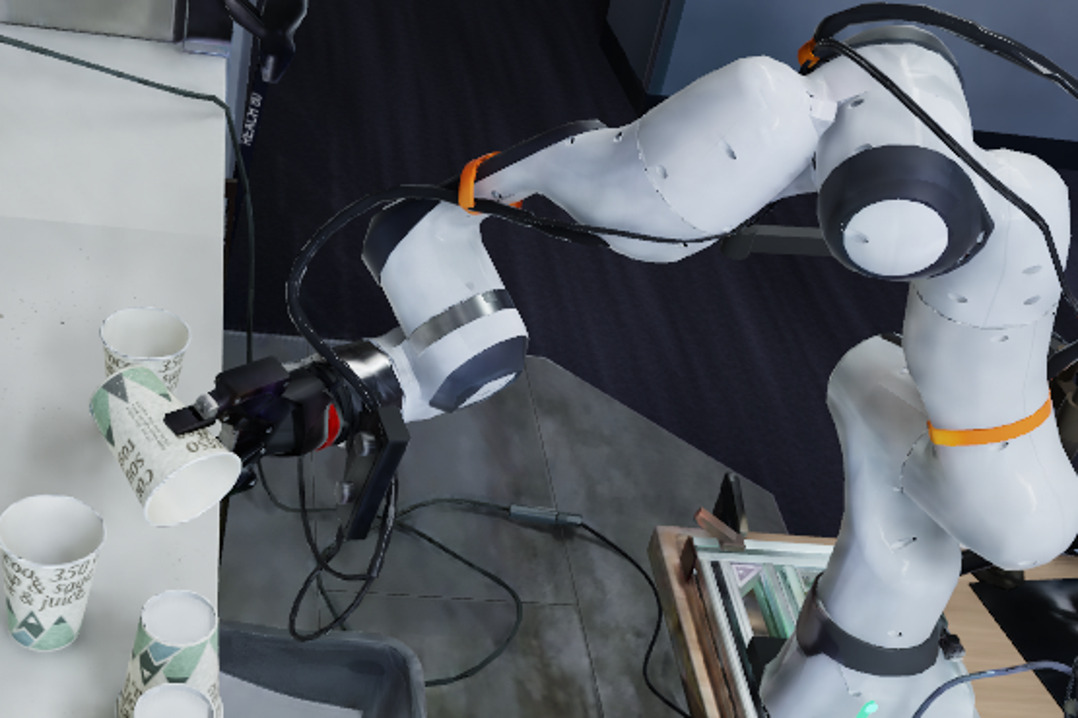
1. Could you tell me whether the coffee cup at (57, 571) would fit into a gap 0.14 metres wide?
Yes
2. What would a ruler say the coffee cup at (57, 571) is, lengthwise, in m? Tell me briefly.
The actual length of the coffee cup at (57, 571) is close to 0.13 metres.
